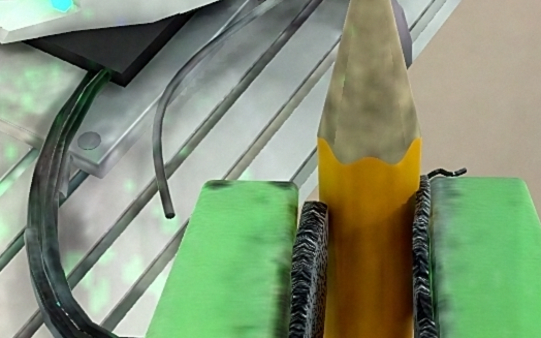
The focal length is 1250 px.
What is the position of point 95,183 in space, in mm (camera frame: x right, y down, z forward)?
(-72, 6, 527)

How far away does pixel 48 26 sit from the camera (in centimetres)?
55.5

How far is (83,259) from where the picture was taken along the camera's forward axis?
50.2 centimetres

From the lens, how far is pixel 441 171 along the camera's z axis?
0.095 meters

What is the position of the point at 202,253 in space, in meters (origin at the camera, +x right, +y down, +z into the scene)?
(-0.004, 0.005, 0.081)

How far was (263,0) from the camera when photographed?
592 millimetres

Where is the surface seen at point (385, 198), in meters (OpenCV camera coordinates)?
(0.008, 0.002, 0.088)

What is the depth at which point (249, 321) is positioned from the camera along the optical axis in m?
0.070

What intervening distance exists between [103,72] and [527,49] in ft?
0.767

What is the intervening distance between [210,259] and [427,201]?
0.059 ft

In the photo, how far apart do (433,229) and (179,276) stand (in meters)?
0.018

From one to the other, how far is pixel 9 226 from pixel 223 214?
1.442 feet

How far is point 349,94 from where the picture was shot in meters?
0.084

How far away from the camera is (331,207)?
3.57 inches

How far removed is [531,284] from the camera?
73mm

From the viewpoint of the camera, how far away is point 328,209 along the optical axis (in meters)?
0.091
